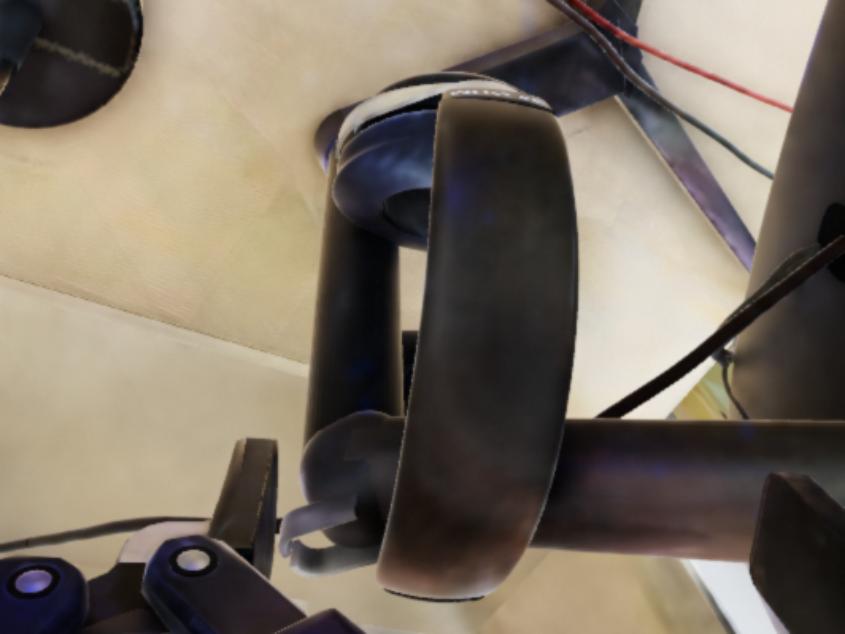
the spot at (35, 97) from fingertips, gripper axes: 7.9 inches to the left, then 2.4 inches up, then 12.0 inches forward
shift to point the fingers at the spot at (607, 545): 2.1 inches to the right, then 2.9 inches down
fingertip-to-black cable at (653, 383) distance: 7.6 inches
the spot at (607, 545) forward separation from fingertips along the approach axis: 3.8 inches
